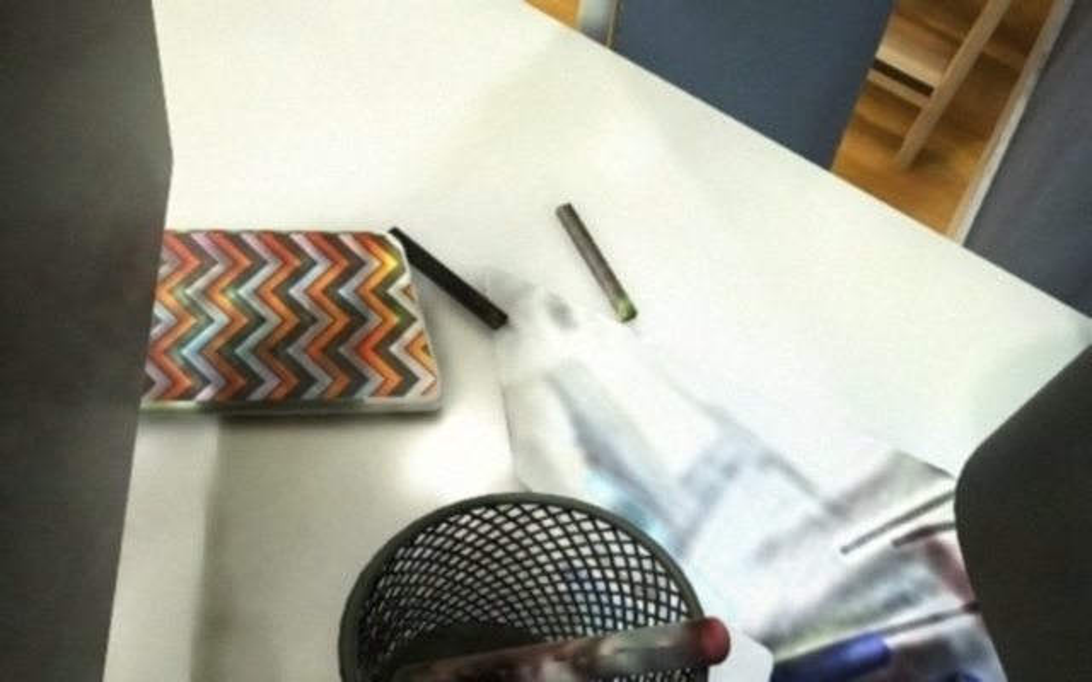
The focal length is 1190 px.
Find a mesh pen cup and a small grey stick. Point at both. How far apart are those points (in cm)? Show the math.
Mesh pen cup: at (371, 655), depth ≈ 38.4 cm
Small grey stick: at (570, 217), depth ≈ 53.1 cm
Gap across the image ≈ 17.1 cm
Depth gap = 53.1 − 38.4 = 14.7 cm
Total distance = √(gap across the image² + depth gap²) = √(17.1² + 14.7²) = 22.5 cm
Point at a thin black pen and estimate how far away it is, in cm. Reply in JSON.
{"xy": [430, 265], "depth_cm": 50.2}
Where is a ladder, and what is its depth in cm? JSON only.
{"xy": [930, 80], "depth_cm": 160.5}
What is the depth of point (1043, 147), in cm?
132.4
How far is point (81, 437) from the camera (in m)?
0.242
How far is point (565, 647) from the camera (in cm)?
35.2
